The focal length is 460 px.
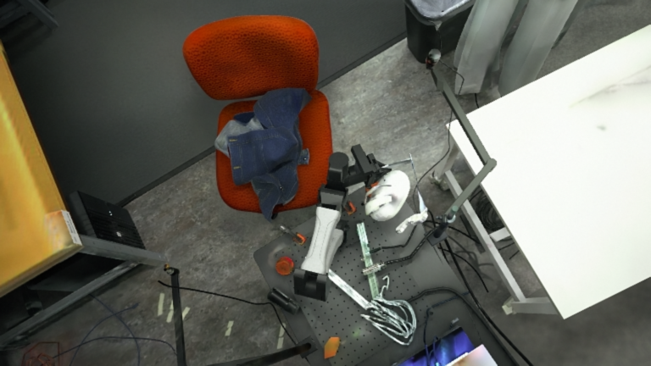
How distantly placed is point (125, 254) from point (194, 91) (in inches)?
42.82

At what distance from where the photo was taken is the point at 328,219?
4.110ft

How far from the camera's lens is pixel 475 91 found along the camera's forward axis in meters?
2.349

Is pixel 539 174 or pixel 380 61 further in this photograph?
pixel 380 61

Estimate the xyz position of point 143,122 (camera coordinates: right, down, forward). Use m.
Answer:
(-1.072, -0.357, 2.683)

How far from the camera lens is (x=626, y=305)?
2111mm

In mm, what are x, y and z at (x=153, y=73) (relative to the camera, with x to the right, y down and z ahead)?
(-1042, -667, 2764)

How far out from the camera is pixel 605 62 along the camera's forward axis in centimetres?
166.5

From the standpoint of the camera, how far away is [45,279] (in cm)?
202.6

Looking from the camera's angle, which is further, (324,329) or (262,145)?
(262,145)

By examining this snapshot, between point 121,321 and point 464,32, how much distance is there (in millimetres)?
2242

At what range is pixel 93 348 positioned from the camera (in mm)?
2368

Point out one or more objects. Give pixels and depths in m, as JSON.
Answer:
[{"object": "jean jacket", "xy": [275, 163], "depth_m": 1.753}, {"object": "dark cylinder", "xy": [292, 307], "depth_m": 1.526}, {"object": "white vr headset", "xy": [396, 191], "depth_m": 1.368}, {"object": "coiled grey cable", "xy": [390, 302], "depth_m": 1.499}]

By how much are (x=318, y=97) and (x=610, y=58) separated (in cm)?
111.7

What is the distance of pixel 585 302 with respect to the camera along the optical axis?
146.4cm

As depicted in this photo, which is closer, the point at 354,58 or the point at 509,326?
the point at 509,326

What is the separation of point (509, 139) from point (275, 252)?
0.932m

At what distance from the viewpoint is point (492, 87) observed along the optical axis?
8.106 feet
